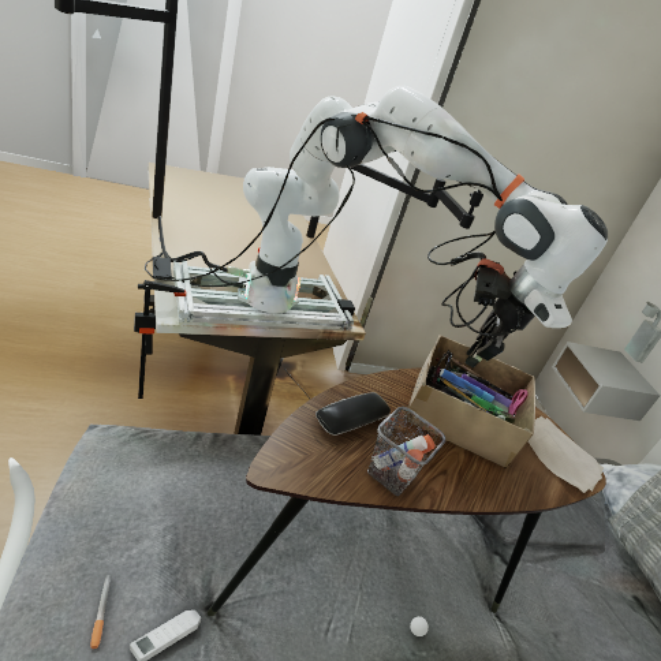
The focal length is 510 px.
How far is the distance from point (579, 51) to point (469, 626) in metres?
2.04

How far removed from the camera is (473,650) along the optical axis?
1.15 metres

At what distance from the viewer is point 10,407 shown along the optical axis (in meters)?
1.97

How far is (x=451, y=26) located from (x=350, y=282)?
1.23 m

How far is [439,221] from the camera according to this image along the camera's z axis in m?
2.30

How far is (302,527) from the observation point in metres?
1.30

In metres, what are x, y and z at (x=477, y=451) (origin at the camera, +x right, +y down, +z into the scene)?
(0.294, 0.242, 1.008)

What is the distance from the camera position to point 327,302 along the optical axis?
1626 mm

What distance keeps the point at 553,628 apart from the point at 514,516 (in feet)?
0.97

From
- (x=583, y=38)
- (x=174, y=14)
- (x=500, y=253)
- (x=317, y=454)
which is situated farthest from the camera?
(x=500, y=253)

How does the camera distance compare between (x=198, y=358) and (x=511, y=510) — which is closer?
(x=511, y=510)

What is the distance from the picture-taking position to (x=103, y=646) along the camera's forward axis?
0.99 meters

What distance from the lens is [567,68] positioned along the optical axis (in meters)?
2.00

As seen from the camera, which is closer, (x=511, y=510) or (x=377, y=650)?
(x=511, y=510)

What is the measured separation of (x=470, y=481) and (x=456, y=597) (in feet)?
1.67

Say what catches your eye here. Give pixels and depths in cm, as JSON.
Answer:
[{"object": "black case", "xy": [348, 411], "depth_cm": 95.9}, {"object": "mesh cup", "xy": [391, 478], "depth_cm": 86.2}, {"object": "flat paper", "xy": [567, 454], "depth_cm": 109.1}]

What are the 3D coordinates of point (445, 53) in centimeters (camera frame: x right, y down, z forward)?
(42.8, -101.8, 192.6)

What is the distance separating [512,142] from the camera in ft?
7.02
